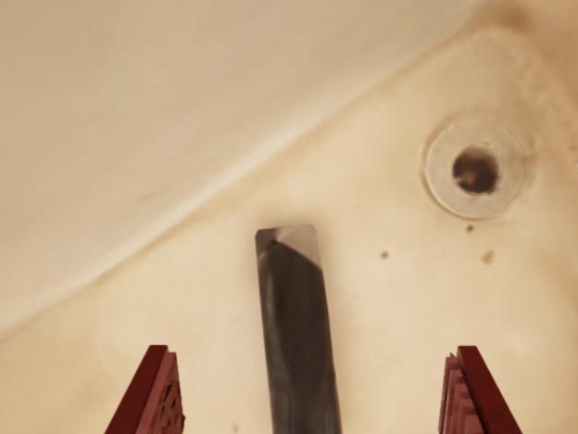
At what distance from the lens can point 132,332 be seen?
0.944 feet

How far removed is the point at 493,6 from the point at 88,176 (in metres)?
0.194

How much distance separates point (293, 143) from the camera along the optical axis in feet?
0.876

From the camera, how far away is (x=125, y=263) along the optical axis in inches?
10.89

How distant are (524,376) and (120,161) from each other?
255mm

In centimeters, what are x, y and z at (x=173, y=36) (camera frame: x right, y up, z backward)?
(-1.9, 3.0, -9.0)

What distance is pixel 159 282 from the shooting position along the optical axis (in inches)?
11.17

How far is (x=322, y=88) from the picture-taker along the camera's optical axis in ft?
0.644

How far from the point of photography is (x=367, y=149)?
0.904 feet

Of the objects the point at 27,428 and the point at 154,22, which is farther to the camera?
the point at 27,428

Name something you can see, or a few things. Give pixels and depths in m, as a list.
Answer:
- dark tube [310, 372]: 0.259 m

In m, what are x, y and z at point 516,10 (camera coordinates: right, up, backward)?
(0.102, 0.092, -0.238)

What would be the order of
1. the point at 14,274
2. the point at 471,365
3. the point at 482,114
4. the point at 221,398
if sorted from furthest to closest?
1. the point at 221,398
2. the point at 482,114
3. the point at 14,274
4. the point at 471,365

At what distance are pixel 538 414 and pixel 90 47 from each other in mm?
306

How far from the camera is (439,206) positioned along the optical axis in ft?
0.931

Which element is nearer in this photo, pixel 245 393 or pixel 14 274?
pixel 14 274

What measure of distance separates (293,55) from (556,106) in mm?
183

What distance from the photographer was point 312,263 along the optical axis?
26.7 centimetres
